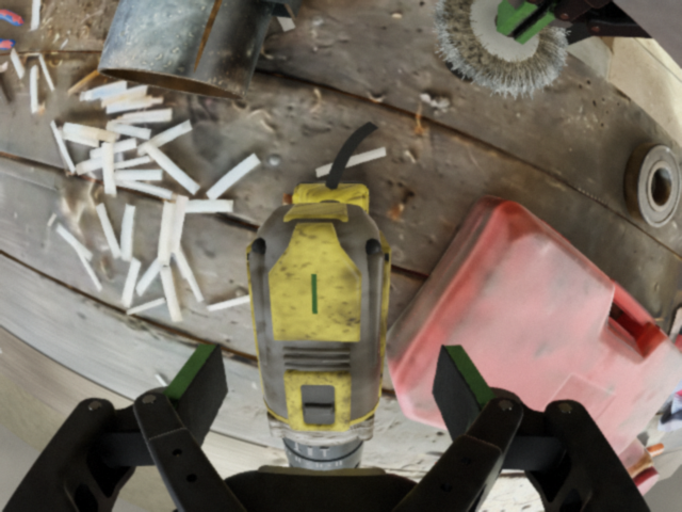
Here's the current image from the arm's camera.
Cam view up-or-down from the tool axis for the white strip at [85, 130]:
up
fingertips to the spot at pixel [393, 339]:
199 mm
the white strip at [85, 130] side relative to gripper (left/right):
left
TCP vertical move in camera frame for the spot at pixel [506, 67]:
up
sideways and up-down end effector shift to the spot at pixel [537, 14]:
right by 113 mm and up by 175 mm
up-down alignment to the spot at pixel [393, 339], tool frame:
down by 81 mm
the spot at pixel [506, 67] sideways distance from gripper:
right by 111 mm
